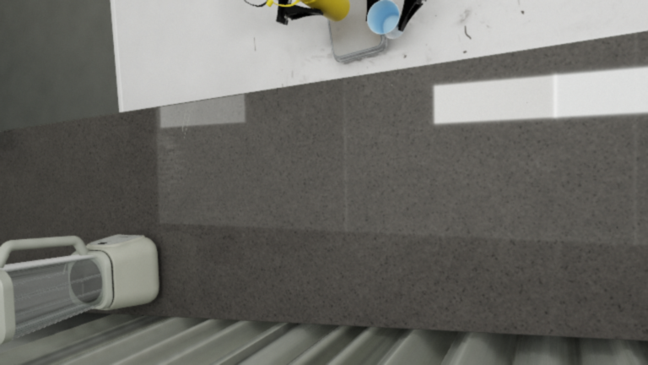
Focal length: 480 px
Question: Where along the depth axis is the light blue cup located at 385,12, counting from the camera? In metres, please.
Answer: 1.11m

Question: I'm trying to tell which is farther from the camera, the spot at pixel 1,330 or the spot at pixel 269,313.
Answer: the spot at pixel 269,313

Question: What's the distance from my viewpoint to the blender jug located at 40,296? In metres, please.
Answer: 1.11m

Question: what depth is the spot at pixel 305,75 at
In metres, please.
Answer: 1.31m

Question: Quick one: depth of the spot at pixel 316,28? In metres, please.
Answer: 1.29m

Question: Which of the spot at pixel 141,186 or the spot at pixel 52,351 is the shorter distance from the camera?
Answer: the spot at pixel 52,351

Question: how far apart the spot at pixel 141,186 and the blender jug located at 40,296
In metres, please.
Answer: 0.44m

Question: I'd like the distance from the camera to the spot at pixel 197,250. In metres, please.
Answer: 1.37m

